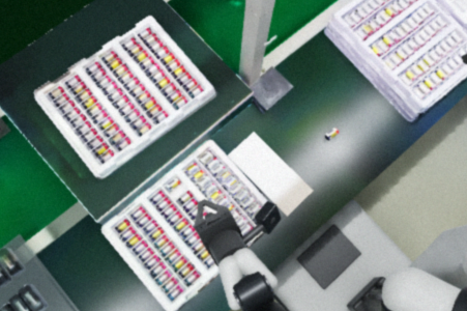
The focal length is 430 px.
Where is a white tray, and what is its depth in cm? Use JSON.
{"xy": [113, 112], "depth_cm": 101.8}
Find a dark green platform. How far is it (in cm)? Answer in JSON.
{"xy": [154, 162], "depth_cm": 102.0}
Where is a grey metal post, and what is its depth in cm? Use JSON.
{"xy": [250, 46], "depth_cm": 98.5}
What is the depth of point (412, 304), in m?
0.621
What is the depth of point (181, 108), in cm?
103.2
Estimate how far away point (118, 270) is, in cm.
102.2
